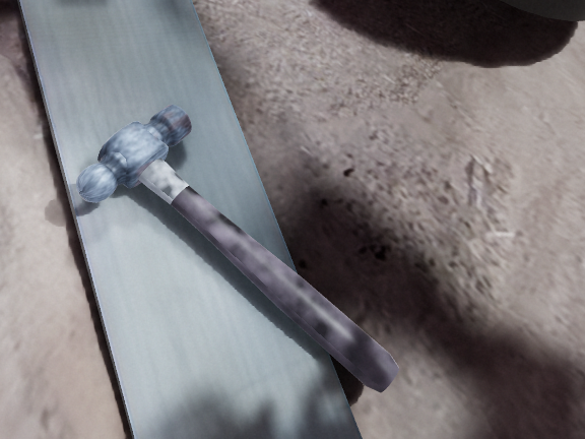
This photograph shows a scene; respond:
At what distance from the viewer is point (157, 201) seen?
0.43m

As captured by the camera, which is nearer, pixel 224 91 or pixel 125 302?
pixel 125 302

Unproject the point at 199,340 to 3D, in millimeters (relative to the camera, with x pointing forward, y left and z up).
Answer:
(397, 58, -76)

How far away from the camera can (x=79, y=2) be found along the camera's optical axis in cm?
48.8

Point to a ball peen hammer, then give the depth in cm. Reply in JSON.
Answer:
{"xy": [121, 151], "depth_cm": 40.8}

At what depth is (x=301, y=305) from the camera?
40.9cm

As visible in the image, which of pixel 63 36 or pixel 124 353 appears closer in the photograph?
pixel 124 353

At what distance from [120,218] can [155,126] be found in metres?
0.07

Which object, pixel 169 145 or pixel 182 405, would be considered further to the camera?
pixel 169 145

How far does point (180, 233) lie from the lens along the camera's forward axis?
42.7 cm

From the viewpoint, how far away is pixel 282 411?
1.292 feet

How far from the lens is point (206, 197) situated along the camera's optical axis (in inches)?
17.59

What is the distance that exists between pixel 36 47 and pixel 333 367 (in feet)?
1.01

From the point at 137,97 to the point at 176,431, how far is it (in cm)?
23.9

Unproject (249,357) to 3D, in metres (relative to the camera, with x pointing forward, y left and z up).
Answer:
(0.403, 0.027, -0.087)

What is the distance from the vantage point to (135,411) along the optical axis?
365 mm

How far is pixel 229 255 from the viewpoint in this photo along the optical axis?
0.41 metres

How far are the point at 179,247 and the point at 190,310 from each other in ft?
0.14
